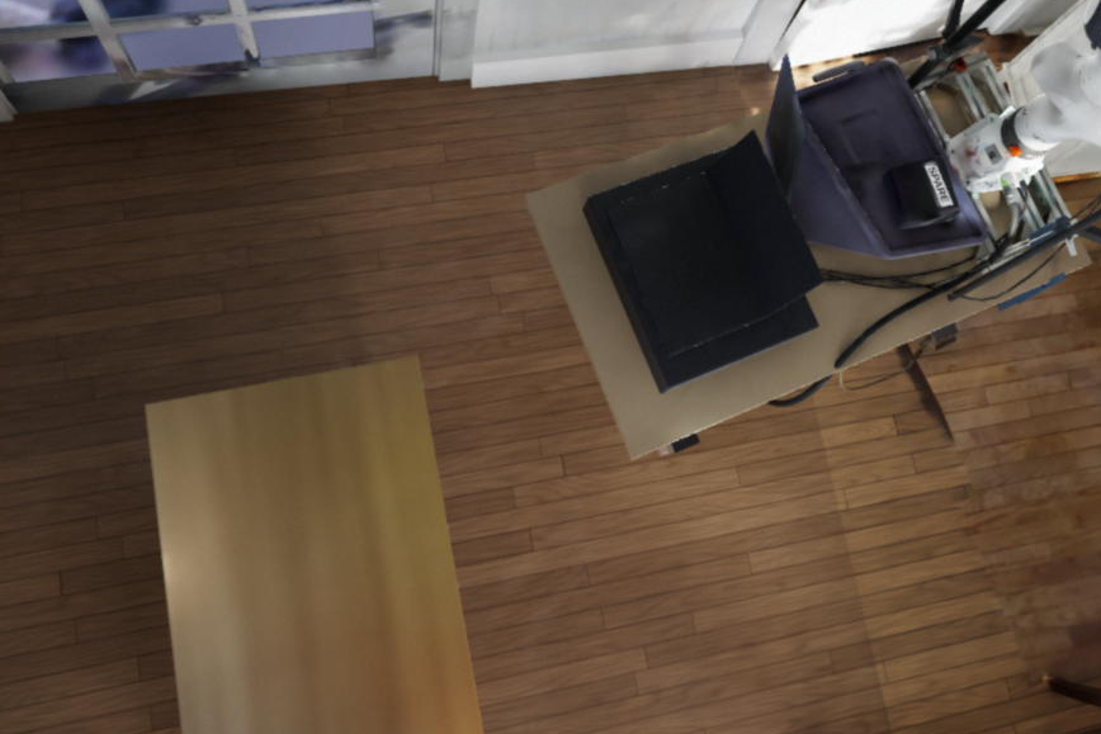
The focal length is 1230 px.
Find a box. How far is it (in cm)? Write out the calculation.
Position in the image: (916, 190)
Endpoints: (911, 162), (930, 224)
Apparent size = √((930 - 911)² + (224 - 162)²) = 65 px
True size ≈ 13.7 cm
Depth = focal length · true size / apparent size = 1230 · 13.7 / 65 = 259.2 cm
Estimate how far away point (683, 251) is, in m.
2.596
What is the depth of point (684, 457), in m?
3.347
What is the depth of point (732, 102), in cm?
371.0
